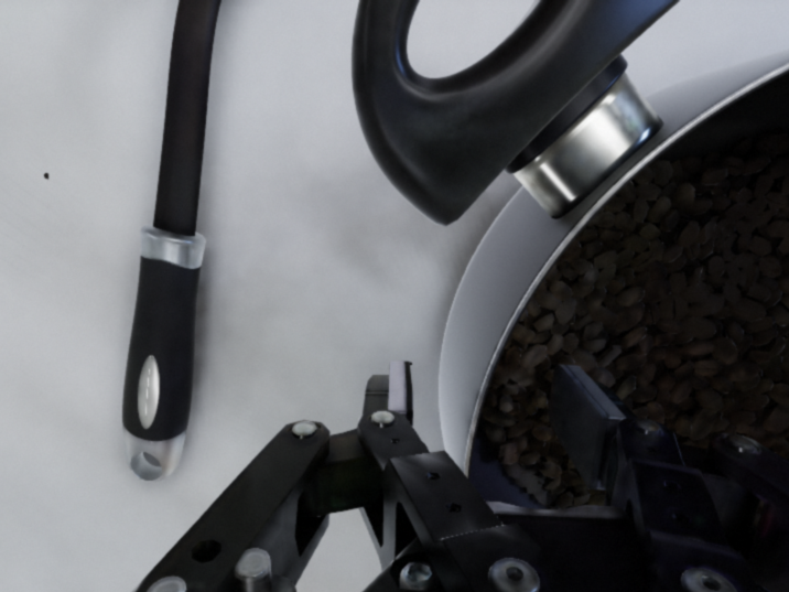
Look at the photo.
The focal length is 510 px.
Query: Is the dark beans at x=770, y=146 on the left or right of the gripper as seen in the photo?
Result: Easy: right.
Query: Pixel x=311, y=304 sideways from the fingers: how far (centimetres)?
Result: 6.6 cm left, more or less.
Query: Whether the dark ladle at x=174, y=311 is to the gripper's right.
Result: no
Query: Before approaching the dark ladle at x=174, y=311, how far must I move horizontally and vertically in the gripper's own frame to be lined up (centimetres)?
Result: Move 11.7 cm left and 1.2 cm up.
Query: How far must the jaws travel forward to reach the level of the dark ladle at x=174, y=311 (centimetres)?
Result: 3.9 cm or so.
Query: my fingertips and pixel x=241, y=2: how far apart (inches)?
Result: 6.8 in away.
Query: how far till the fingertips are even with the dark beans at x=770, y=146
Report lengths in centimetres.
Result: 6.5 cm more.
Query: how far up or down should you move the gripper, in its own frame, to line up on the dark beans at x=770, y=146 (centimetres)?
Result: You'd move 7.6 cm up.
